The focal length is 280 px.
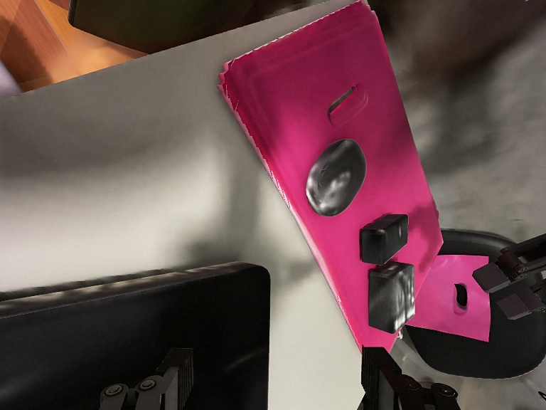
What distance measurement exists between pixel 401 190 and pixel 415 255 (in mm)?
105

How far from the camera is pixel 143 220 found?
0.19 metres

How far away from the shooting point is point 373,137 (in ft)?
1.17

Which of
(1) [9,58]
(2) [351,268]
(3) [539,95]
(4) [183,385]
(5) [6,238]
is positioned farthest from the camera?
(1) [9,58]

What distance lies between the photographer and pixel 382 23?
0.67 metres

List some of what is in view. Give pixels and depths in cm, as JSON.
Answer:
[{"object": "black power adapters", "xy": [392, 230], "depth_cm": 31.5}]

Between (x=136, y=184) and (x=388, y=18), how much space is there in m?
0.72

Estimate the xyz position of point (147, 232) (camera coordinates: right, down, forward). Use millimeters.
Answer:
(-84, 18, 188)

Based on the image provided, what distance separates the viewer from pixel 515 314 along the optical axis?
0.26 metres

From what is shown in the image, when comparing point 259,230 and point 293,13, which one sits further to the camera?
point 293,13

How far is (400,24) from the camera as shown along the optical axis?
2.124 ft

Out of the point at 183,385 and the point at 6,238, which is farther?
the point at 6,238

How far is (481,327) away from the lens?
30.64 inches

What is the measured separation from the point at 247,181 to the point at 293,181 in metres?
0.05

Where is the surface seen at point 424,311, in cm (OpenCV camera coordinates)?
(43.8, 30.8, 81.7)

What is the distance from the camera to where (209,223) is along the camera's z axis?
0.22 metres

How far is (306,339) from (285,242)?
103mm

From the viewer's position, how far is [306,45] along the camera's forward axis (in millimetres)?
279
